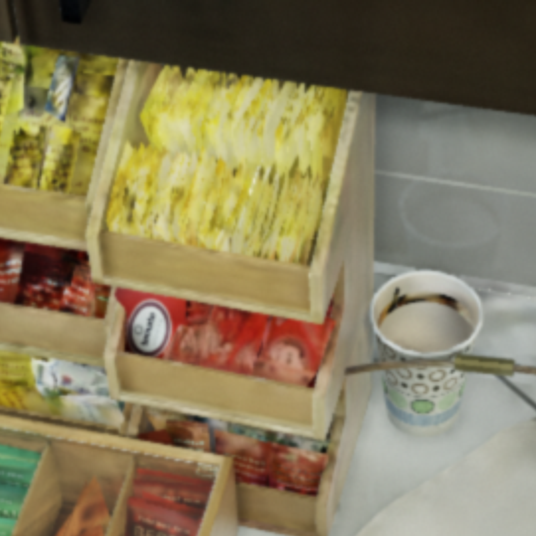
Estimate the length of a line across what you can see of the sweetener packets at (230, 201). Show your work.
True size ≈ 14.2 cm
Edge pixels: (114, 181), (318, 216)
Size in pixels = √((318 − 114)² + (216 − 181)²) = 207 px
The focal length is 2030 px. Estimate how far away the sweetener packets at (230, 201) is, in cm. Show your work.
Distance from the camera = focal length × true size / size in pixels = 2030 × 14.2 / 207 = 139.3 cm
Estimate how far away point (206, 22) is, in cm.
103.0
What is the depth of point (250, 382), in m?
1.464
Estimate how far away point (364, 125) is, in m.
1.413
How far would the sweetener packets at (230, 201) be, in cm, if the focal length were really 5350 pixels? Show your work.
Distance from the camera = focal length × true size / size in pixels = 5350 × 14.2 / 207 = 367.0 cm
